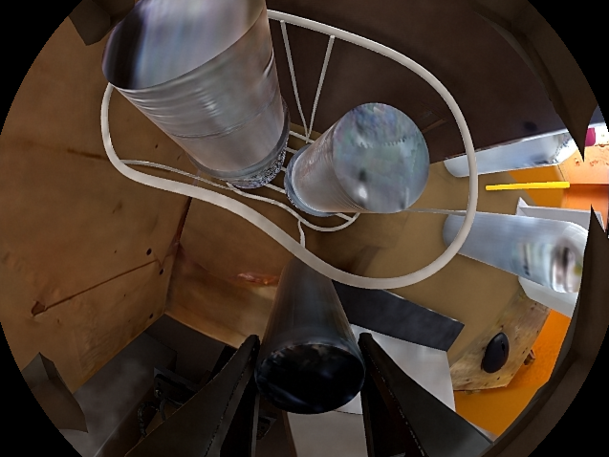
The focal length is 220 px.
How far is the black mouse @ (499, 349) from me, looking through this camera? 240mm
I'd like the distance from the camera to the dark-topped cylinder @ (297, 301). 101mm
Let me know the depth of the white wire cup holder @ (324, 28). 58mm
